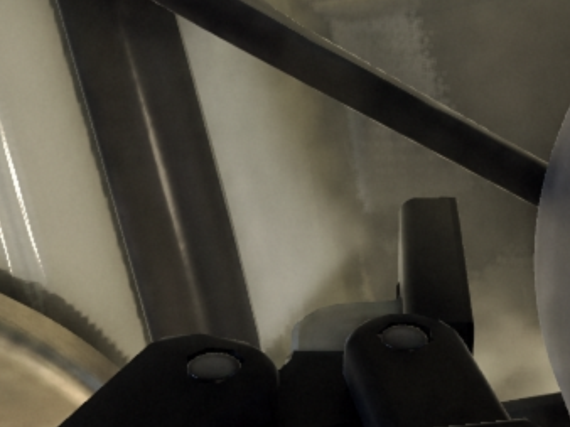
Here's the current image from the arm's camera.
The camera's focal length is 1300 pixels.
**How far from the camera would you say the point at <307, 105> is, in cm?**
27.4 centimeters

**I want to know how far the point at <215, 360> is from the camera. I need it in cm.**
12.3 centimeters

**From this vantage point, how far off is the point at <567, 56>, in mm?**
273 millimeters

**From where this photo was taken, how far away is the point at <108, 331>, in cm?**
26.7 centimeters

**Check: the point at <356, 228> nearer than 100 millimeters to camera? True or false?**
false

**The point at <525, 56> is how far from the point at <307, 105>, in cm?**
4.7 centimeters

